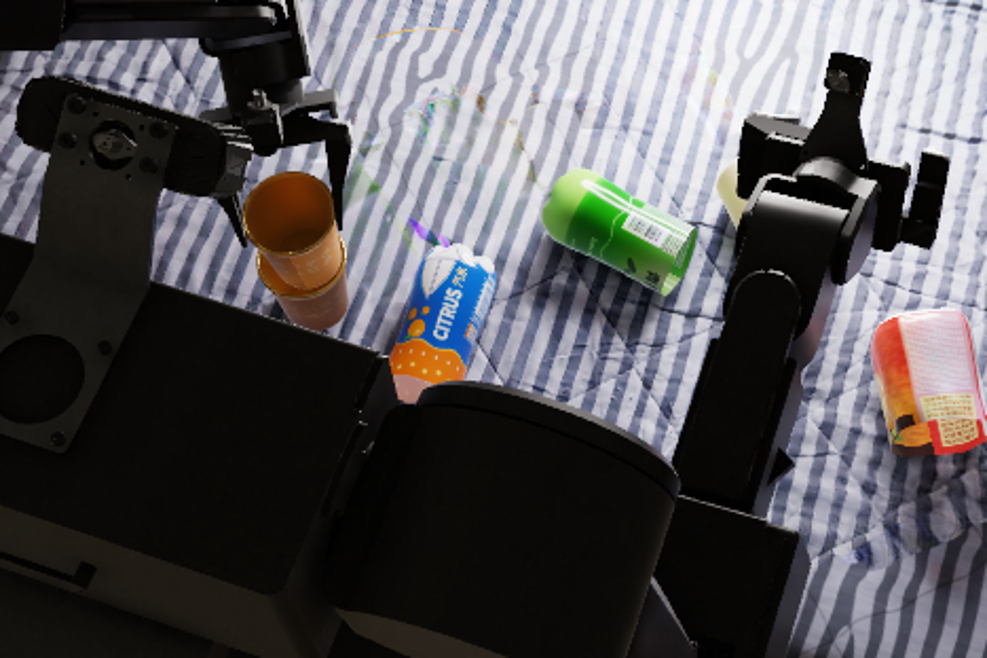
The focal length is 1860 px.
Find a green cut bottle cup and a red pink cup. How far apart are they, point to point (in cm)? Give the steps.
Green cut bottle cup: pixel (656, 240), depth ≈ 150.9 cm
Red pink cup: pixel (933, 398), depth ≈ 142.0 cm
Difference in the image plane ≈ 24.1 cm
Depth difference = 150.9 − 142.0 = 8.9 cm
Distance = √(difference in the image plane² + depth difference²) = √(24.1² + 8.9²) = 25.7 cm
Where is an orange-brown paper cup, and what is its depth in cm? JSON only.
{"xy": [280, 225], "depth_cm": 146.1}
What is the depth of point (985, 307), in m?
1.538
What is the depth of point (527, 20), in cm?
168.2
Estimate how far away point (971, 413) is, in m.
1.417
